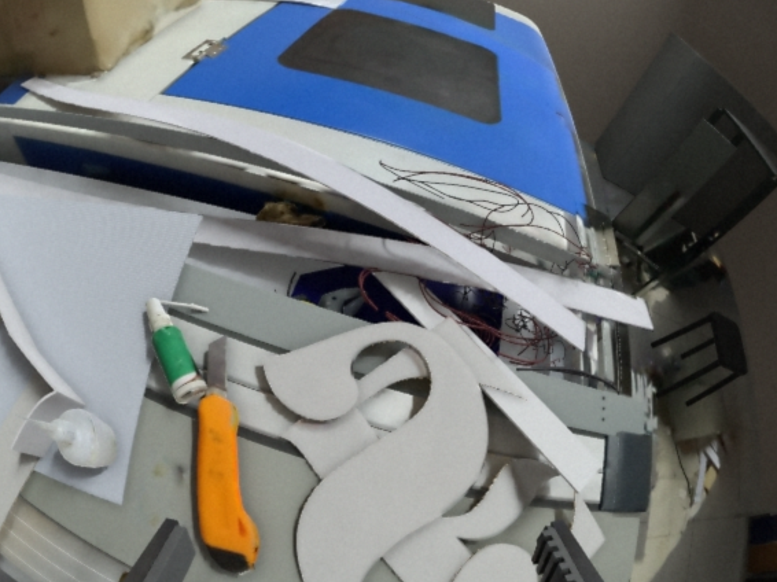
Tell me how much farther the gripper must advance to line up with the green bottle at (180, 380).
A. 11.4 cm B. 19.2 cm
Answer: B
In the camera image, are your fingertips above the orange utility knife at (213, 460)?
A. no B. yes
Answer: A
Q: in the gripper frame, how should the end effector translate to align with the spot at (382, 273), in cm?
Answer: 1.8 cm to the right; 1.9 cm up.
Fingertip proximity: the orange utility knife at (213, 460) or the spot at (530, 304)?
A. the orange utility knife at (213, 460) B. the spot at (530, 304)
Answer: A
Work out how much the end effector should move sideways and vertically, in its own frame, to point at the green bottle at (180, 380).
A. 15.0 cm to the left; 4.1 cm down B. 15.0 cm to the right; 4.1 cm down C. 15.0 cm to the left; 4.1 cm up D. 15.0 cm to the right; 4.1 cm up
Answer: A
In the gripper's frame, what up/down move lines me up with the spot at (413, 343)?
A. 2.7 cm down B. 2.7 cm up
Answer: A
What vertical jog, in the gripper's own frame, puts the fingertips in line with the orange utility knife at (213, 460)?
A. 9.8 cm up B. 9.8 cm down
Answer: B
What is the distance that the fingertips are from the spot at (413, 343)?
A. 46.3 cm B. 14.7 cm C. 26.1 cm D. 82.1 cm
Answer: C
